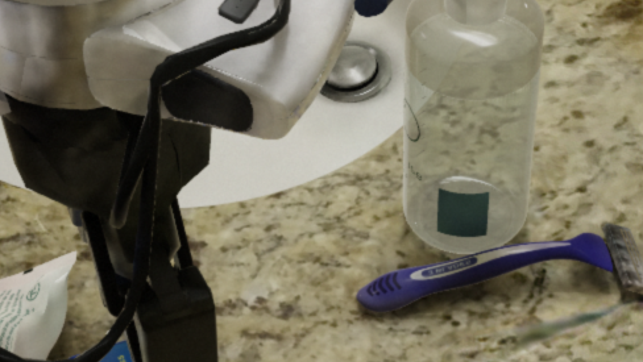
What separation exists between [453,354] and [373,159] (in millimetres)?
124

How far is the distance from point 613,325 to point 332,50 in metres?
0.261

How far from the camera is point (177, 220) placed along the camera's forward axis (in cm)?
65.6

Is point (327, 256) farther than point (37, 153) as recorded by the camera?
Yes

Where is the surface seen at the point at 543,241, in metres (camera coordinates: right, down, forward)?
(0.098, 0.027, 0.782)

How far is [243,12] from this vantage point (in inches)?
22.11

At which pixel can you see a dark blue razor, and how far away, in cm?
(588, 252), 78.0 cm

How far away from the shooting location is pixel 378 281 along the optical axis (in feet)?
2.572

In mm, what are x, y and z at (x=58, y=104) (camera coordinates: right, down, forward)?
(-85, -25, 573)

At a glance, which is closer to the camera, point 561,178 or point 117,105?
point 117,105

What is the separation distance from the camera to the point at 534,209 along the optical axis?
2.703 feet

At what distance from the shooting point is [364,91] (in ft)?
3.616

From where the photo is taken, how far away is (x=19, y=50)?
1.837 feet

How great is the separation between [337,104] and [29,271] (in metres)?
0.354

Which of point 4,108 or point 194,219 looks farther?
point 194,219

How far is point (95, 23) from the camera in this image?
0.548 metres

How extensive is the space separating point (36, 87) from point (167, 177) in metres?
0.067

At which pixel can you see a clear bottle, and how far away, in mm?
(475,74), 717 mm

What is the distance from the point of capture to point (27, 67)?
1.851ft
